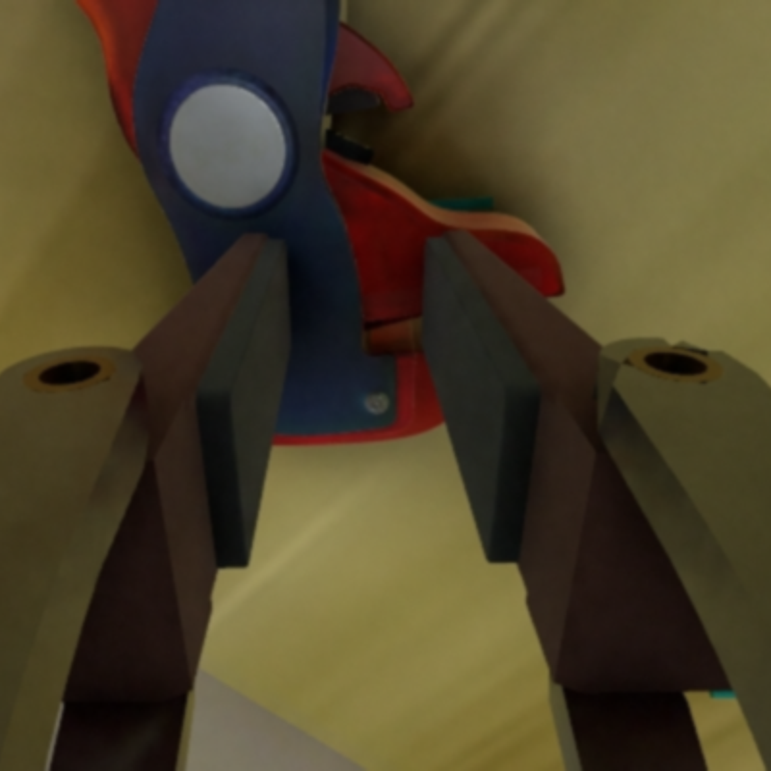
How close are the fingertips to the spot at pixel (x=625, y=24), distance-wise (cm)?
6.7 cm
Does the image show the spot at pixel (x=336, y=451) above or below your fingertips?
Below
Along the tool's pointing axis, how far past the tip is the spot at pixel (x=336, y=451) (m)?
0.026 m
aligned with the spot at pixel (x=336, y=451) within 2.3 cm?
No
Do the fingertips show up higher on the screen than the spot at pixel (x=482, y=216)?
No
